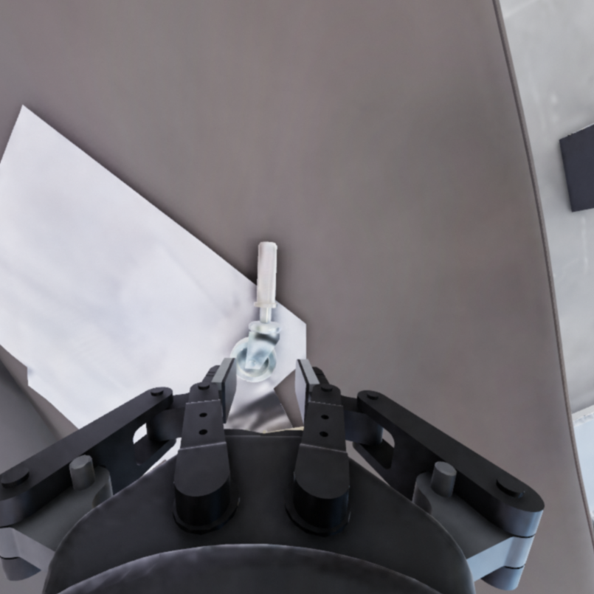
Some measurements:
Operator: what is distance of point (279, 358) to the camera
Write numbers in words.
Robot: twenty-three centimetres
Operator: What's the depth to point (532, 47)? Write numbers in words.
Robot: fifty-seven centimetres
Operator: Quick one: depth of point (133, 13)? Write numbers in words.
Robot: twenty centimetres
Operator: Assess if point (418, 114) is at a larger distance from the camera than point (165, 412).
Robot: yes
Operator: Please report the distance between the lens and point (41, 279). Write numbers in words.
Robot: twenty centimetres
